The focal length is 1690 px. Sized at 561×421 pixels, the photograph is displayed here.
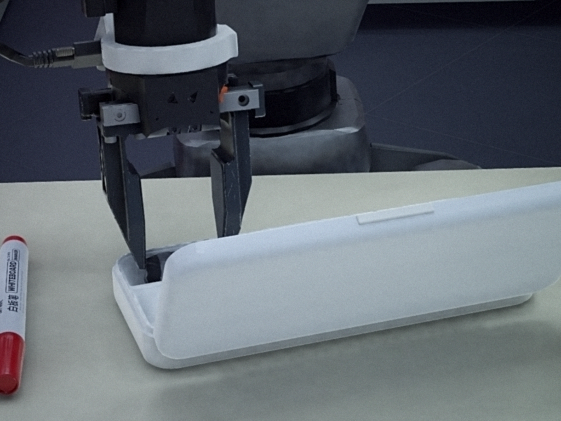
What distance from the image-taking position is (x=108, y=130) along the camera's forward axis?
2.616ft

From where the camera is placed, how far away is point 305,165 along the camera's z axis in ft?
3.677

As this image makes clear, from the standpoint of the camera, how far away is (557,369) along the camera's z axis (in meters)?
0.780

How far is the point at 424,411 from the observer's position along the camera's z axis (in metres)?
0.751

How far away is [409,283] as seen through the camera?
764 mm

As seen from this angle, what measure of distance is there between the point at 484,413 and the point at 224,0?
0.388 meters

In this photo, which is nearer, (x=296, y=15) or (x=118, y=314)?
(x=118, y=314)

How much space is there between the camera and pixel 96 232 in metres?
0.914

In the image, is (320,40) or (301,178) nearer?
(301,178)

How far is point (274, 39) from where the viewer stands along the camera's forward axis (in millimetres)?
1067

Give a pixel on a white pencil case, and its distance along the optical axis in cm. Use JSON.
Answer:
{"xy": [391, 248], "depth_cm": 72.9}

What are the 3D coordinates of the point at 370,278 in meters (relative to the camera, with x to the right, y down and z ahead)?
(0.040, 0.030, 0.748)

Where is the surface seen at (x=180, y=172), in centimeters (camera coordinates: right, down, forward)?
(-6.7, -2.5, 113.5)

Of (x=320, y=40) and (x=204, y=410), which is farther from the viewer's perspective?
(x=320, y=40)

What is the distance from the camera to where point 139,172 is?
1.169m

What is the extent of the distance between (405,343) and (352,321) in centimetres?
3.7

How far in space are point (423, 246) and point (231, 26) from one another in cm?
35.9

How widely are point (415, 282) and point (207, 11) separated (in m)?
0.161
